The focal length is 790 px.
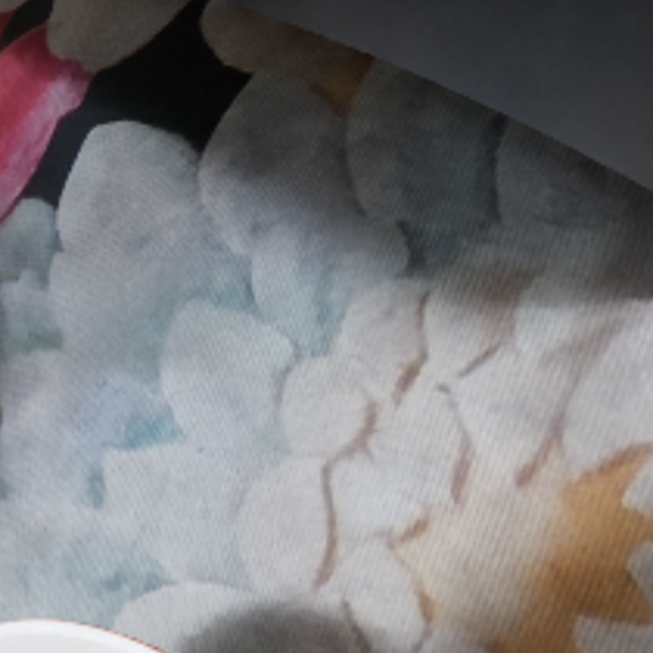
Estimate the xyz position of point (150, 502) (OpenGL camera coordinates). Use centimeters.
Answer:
(-5.9, -5.7, -25.4)

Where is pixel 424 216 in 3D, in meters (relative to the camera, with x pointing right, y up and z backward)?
(0.029, 0.033, -0.234)

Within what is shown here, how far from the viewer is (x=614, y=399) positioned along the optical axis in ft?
0.633

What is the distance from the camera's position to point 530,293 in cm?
21.2

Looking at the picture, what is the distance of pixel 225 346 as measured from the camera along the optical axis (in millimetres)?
255

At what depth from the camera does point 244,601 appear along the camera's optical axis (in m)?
0.228

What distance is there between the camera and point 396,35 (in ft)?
0.585

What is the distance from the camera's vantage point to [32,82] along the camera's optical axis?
1.168ft

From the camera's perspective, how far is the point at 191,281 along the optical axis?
0.886ft

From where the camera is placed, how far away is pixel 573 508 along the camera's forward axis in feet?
0.623

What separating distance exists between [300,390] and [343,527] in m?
0.044

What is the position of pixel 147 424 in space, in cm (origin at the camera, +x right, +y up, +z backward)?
(-6.1, -3.2, -26.3)

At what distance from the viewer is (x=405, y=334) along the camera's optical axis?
0.226m
